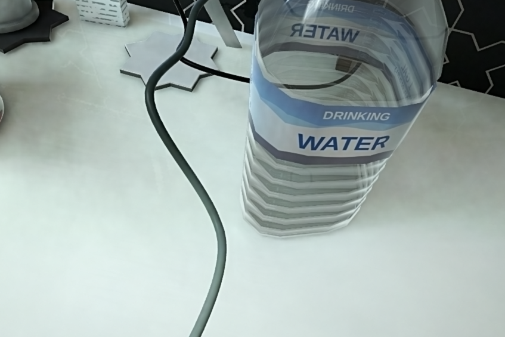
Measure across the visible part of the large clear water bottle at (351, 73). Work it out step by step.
Actual size ≈ 12.6 cm
Endpoints: (251, 64), (436, 81)
Apparent size = √((436 − 251)² + (81 − 64)²) = 186 px
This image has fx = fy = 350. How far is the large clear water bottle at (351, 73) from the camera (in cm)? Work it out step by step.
Depth = focal length × actual size ÷ apparent size = 350 × 12.6 ÷ 186 = 23.7 cm
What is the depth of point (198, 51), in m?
0.54
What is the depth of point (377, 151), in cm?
26.7
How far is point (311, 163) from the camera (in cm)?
26.1
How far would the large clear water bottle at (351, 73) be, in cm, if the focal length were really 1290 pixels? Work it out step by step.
Depth = focal length × actual size ÷ apparent size = 1290 × 12.6 ÷ 186 = 87.4 cm
